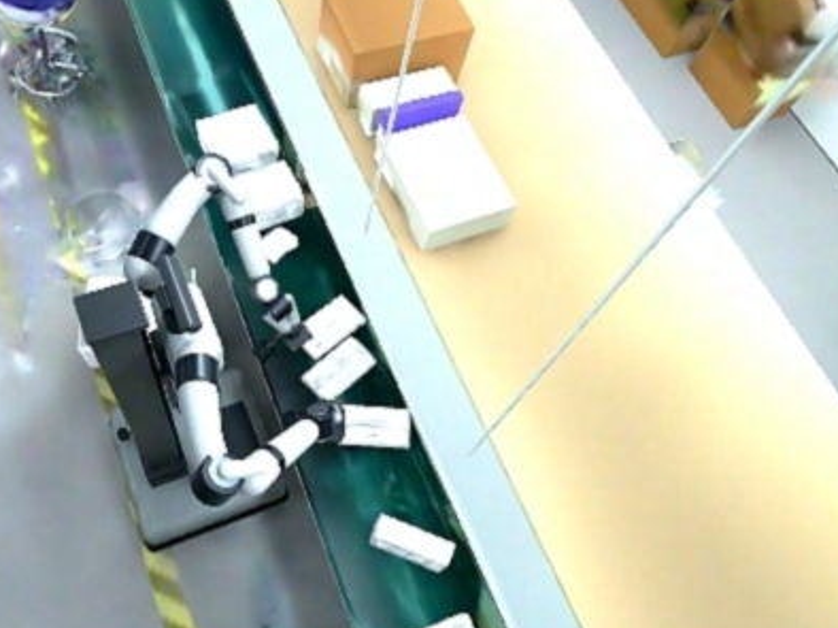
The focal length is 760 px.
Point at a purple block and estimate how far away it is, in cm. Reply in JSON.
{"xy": [424, 109], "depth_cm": 163.5}
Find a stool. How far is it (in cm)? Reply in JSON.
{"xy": [39, 20], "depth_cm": 278.0}
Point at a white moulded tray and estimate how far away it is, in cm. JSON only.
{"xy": [386, 420], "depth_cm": 194.0}
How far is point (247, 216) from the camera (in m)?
1.701
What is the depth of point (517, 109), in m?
1.795
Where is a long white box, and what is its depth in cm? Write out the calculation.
Pixel: (477, 199)
Endpoints: (417, 127), (473, 236)
Span in the image = sqrt((473 - 417)^2 + (236 - 127)^2) = 123 px
Real span ≈ 27.0 cm
Distance from the camera = focal length * real span / span in the image = 760 * 27.0 / 123 = 166.8 cm
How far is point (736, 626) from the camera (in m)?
1.331
